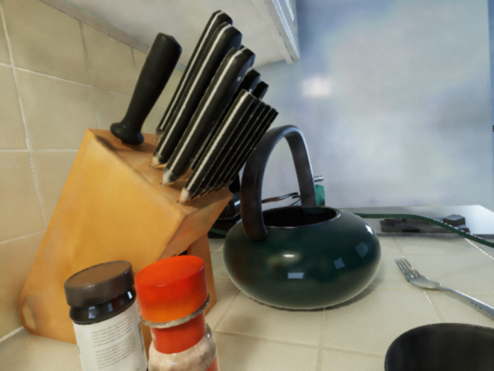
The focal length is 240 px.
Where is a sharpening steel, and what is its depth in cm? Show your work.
Position in the image: (168, 59)
Edge pixels: (122, 142), (175, 39)
Apparent size = √((175 − 122)² + (142 − 39)²) = 116 px
Real size ≈ 10.0 cm
Distance from the camera = focal length × real size / apparent size = 240 × 10.0 / 116 = 20.7 cm
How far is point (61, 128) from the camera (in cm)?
37.1
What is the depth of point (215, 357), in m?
0.162
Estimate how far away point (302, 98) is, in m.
0.741
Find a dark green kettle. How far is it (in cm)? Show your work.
Position in the image: (275, 272)
Edge pixels: (242, 173), (338, 303)
Apparent size = √((338 − 242)² + (303 − 173)²) = 162 px
Real size ≈ 17.4 cm
Distance from the camera = focal length × real size / apparent size = 240 × 17.4 / 162 = 25.8 cm
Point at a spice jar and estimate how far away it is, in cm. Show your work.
Position in the image: (194, 337)
Edge pixels: (152, 340), (211, 332)
Apparent size = √((211 − 152)² + (340 − 332)²) = 60 px
Real size ≈ 3.7 cm
Distance from the camera = focal length × real size / apparent size = 240 × 3.7 / 60 = 14.8 cm
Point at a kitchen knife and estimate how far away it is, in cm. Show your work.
Position in the image: (230, 124)
Edge pixels: (182, 203), (249, 92)
Apparent size = √((249 − 182)² + (203 − 92)²) = 130 px
Real size ≈ 10.3 cm
Distance from the camera = focal length × real size / apparent size = 240 × 10.3 / 130 = 19.0 cm
